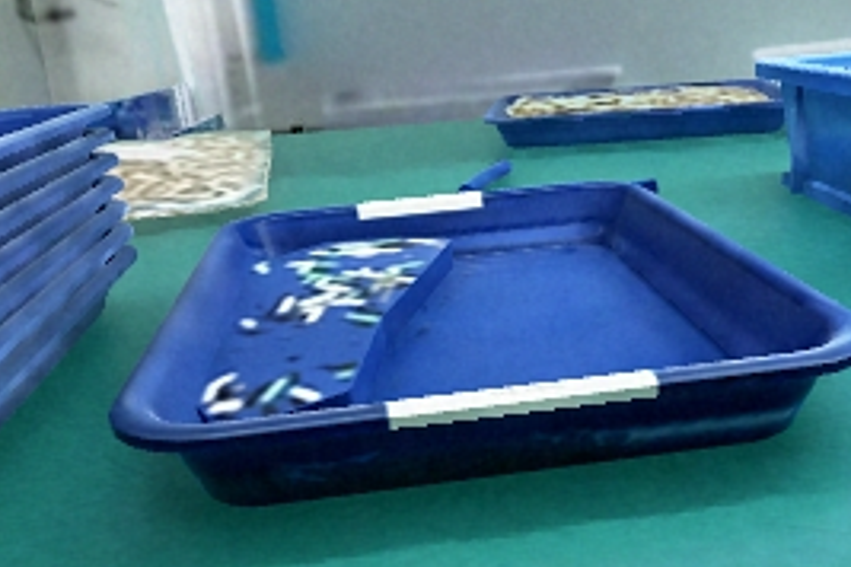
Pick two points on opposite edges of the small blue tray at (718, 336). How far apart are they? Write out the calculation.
Real span ≈ 16.6 cm
Edges: (127, 377), (812, 288)
Span in pixels = sqrt((812 - 127)^2 + (377 - 288)^2) = 691 px
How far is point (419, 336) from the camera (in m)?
0.303
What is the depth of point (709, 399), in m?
0.206
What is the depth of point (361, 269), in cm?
34.2
